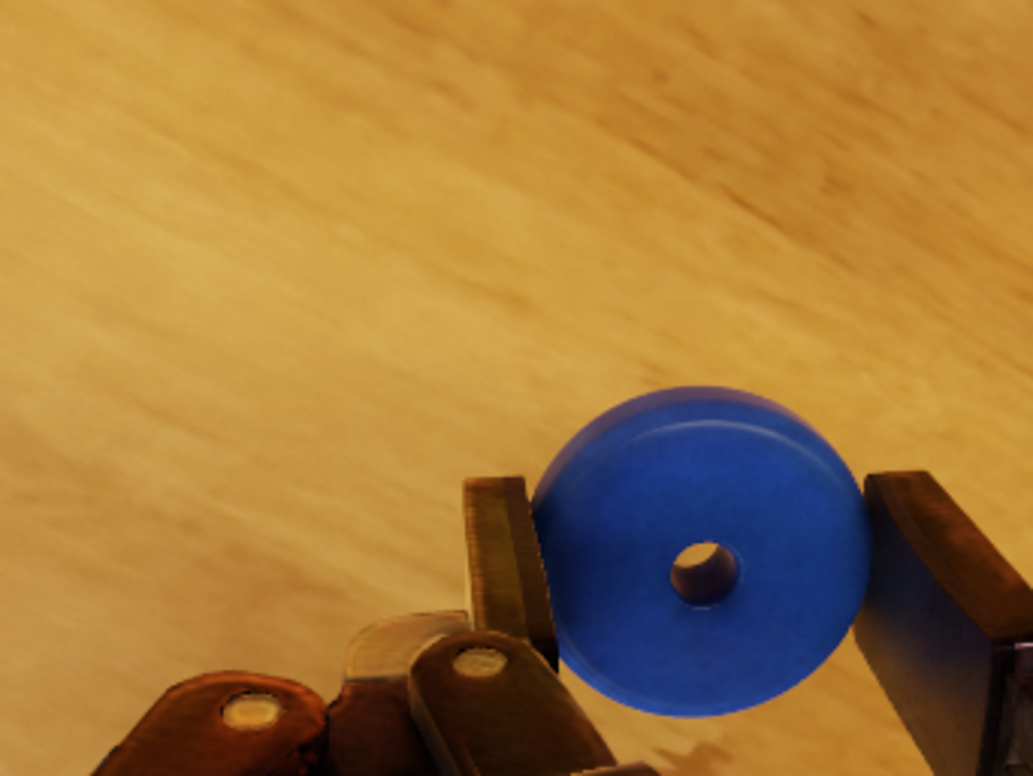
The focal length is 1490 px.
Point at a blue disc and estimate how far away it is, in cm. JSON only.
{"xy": [678, 475], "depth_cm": 15.8}
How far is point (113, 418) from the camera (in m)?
0.23
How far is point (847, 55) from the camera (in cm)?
21.6
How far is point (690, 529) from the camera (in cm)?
16.0
